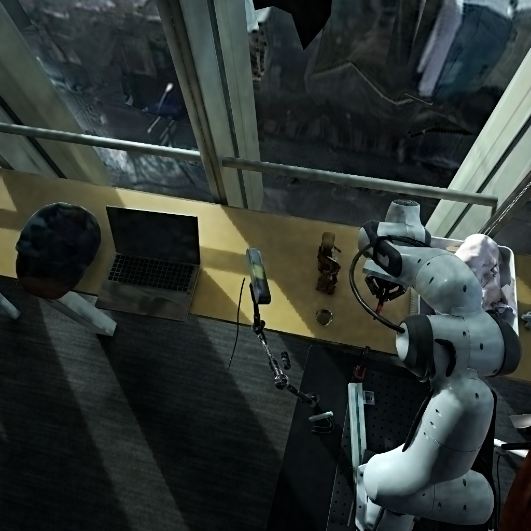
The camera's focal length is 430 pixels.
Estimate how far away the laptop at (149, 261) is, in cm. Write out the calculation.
True span ≈ 37.0 cm
Opposite edges: (143, 316), (156, 211)
Span in pixels = √((156 - 143)² + (316 - 211)²) = 106 px
Depth = focal length × true span / span in pixels = 430 × 37.0 / 106 = 150.1 cm
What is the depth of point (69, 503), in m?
1.957
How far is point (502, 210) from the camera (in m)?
1.417
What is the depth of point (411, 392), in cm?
135.3
